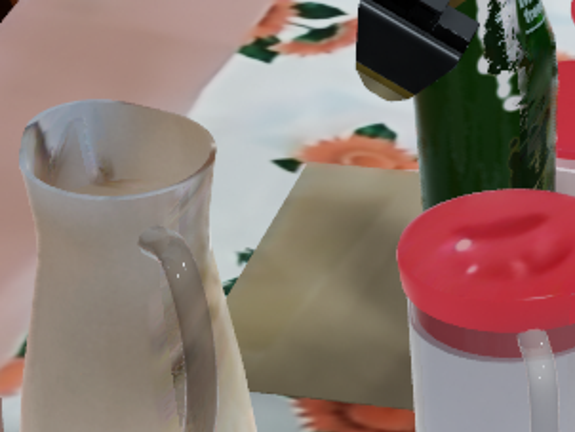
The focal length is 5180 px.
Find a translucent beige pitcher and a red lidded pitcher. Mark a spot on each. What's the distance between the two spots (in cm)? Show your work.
Translucent beige pitcher: pixel (162, 375), depth ≈ 279.7 cm
Red lidded pitcher: pixel (501, 429), depth ≈ 276.3 cm
Offset across the image ≈ 18.7 cm
Depth offset = 279.7 - 276.3 = 3.4 cm
Total distance = sqrt(offset across the image^2 + depth offset^2) = sqrt(18.7^2 + 3.4^2) = 19.0 cm
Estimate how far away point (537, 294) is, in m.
2.72
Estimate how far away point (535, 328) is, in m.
2.73
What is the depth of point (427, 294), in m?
2.73
